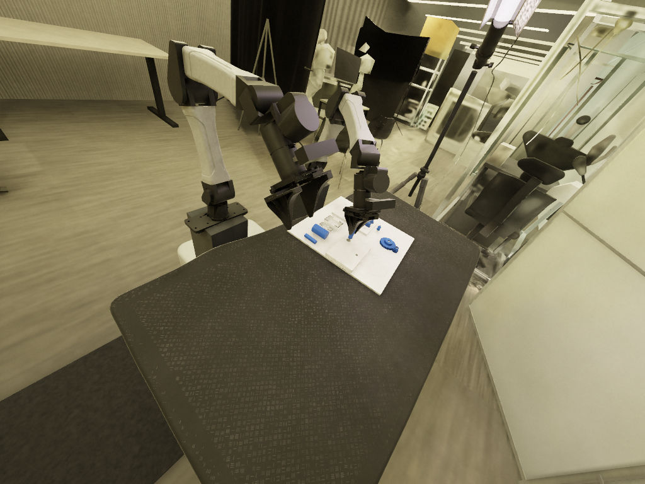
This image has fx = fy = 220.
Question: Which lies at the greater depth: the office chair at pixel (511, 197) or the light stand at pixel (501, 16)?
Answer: The office chair

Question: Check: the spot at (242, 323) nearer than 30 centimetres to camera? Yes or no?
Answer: No

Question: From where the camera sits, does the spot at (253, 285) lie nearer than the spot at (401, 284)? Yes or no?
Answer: Yes

